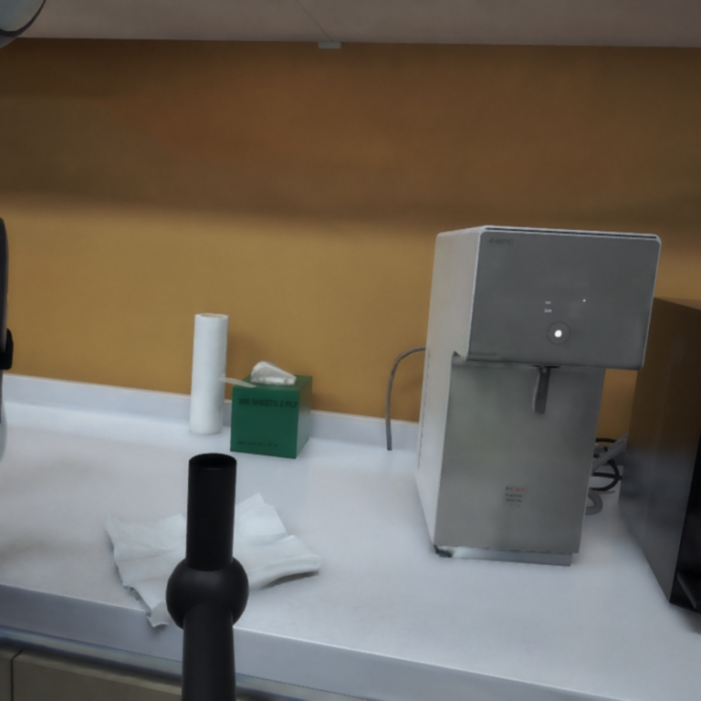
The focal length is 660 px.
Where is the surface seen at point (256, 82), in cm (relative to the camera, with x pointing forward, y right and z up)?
(115.7, -16.7, 47.3)

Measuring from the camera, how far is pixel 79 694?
67.6 cm

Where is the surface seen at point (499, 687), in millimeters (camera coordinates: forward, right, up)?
(570, 130, -293)

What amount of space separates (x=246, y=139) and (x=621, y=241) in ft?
2.487

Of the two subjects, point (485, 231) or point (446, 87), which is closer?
point (485, 231)

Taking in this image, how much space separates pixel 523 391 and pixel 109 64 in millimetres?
975

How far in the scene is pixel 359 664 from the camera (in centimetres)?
59.3

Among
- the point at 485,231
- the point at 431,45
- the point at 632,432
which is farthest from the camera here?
the point at 431,45

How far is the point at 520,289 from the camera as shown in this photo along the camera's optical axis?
635 mm

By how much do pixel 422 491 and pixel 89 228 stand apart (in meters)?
0.820

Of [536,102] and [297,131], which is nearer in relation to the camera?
[536,102]

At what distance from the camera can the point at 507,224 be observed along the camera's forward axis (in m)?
1.109

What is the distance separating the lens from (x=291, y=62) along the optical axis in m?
1.140

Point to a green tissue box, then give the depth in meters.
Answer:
(277,398), 1.079 meters

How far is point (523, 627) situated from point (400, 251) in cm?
67.9

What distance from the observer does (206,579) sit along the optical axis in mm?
271

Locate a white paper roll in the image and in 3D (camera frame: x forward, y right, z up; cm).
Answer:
(207, 423), at (117.9, -25.7, -13.1)

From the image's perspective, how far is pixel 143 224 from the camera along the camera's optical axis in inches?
48.75

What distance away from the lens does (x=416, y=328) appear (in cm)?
116.5
